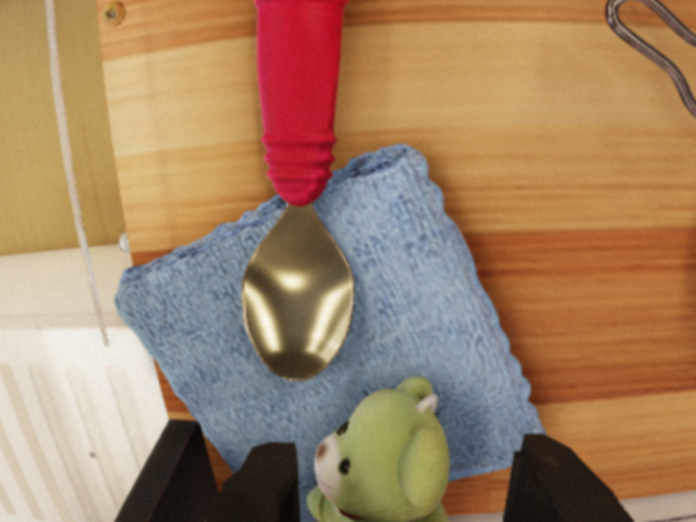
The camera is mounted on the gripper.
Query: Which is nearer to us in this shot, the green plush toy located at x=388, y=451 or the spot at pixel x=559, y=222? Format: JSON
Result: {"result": "green plush toy located at x=388, y=451"}
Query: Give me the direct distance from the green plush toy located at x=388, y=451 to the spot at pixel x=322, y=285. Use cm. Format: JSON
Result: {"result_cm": 5.0}
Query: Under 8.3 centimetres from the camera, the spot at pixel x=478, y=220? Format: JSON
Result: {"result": false}
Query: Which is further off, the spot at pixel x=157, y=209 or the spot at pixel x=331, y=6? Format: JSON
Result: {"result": "spot at pixel x=157, y=209"}
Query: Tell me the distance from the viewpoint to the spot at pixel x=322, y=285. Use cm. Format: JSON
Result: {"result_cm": 15.9}
